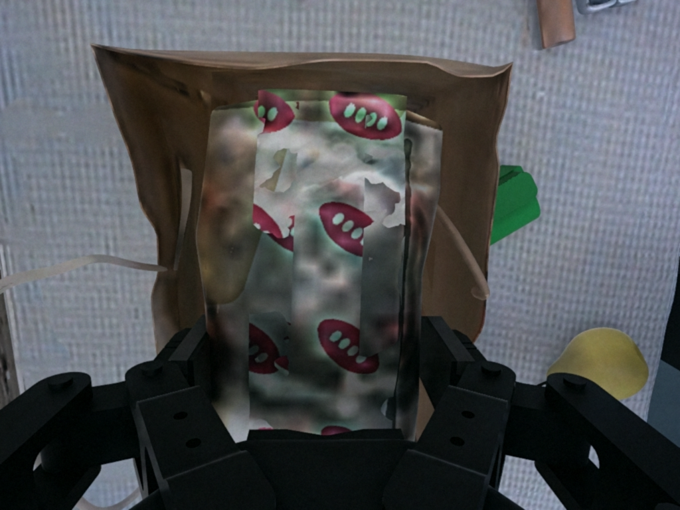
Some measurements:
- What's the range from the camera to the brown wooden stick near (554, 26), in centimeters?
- 38.5 cm
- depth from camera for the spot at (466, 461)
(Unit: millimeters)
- 69 mm
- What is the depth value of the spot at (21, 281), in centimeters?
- 10.1 cm
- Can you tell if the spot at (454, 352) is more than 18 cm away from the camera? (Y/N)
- N
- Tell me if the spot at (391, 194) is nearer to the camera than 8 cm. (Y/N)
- N
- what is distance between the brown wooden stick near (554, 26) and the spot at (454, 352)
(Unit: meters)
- 0.387 m
